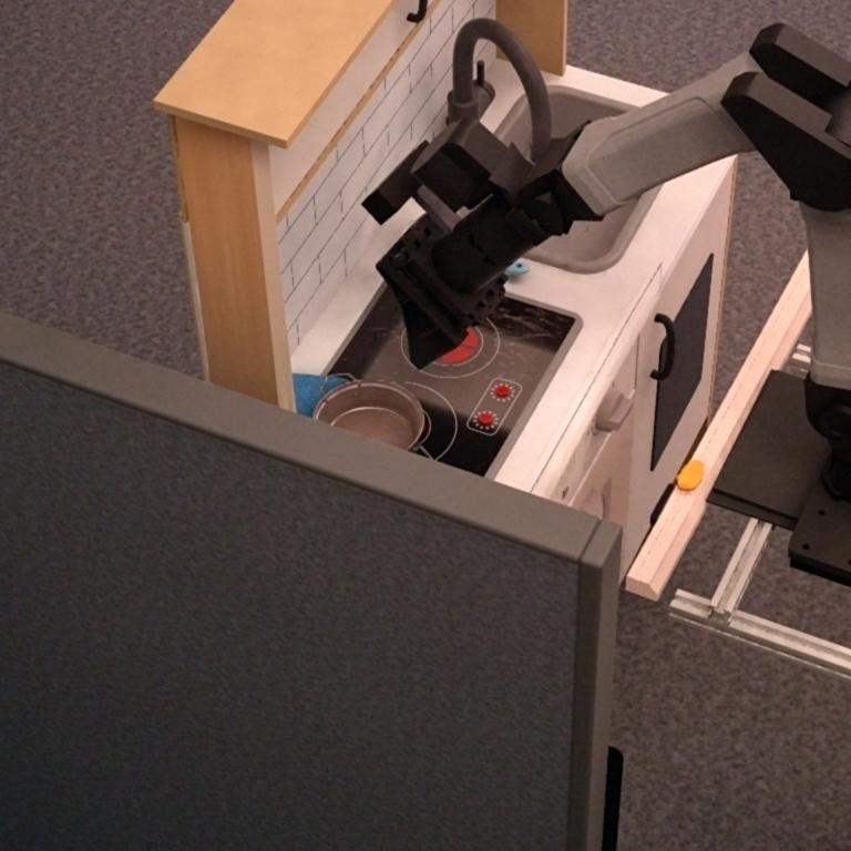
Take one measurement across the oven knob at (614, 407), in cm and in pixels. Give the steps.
Physical size ≈ 4.1 cm
Edges: (602, 430), (623, 393)
Size in pixels = √((623 − 602)² + (430 − 393)²) = 43 px
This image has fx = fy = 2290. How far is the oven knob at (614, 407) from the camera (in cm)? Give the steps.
Distance from the camera = focal length × physical size / size in pixels = 2290 × 4.1 / 43 = 218.3 cm
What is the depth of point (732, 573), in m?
1.947
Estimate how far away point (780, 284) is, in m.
3.068
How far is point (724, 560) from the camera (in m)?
2.764
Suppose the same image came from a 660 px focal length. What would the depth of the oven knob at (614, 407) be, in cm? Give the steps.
Distance from the camera = focal length × physical size / size in pixels = 660 × 4.1 / 43 = 62.9 cm
